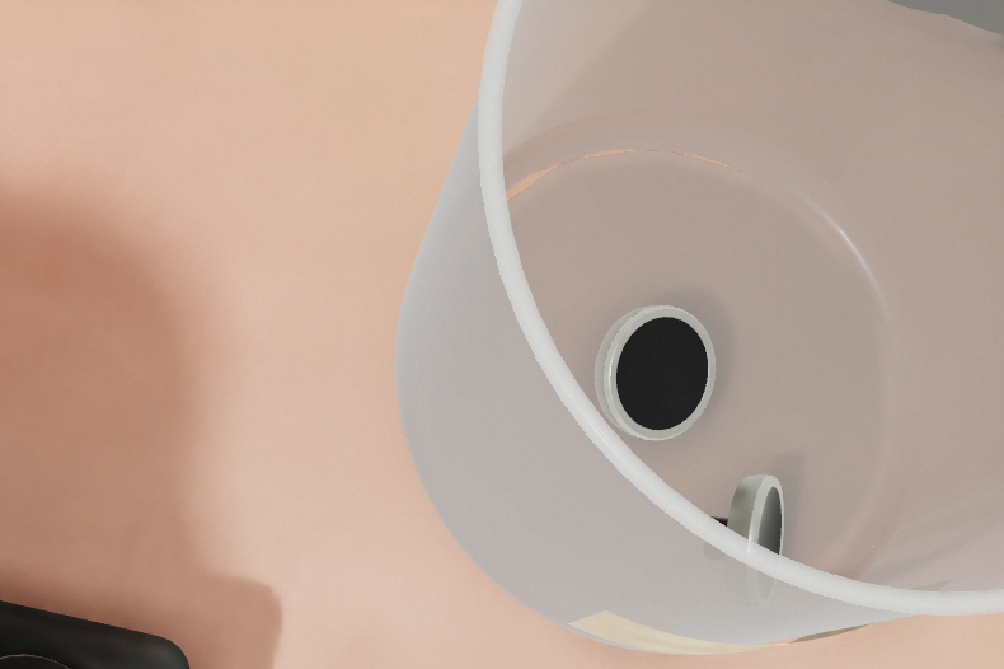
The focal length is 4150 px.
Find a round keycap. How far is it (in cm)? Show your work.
Location: (671, 364)
Edge pixels: (655, 305), (655, 439)
Apparent size = 439 - 305 = 134 px
Actual size ≈ 1.6 cm
Distance = focal length × actual size / apparent size = 4150 × 1.6 / 134 = 49.6 cm
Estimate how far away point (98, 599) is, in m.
0.50
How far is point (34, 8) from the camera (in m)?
0.51
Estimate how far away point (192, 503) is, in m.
0.50
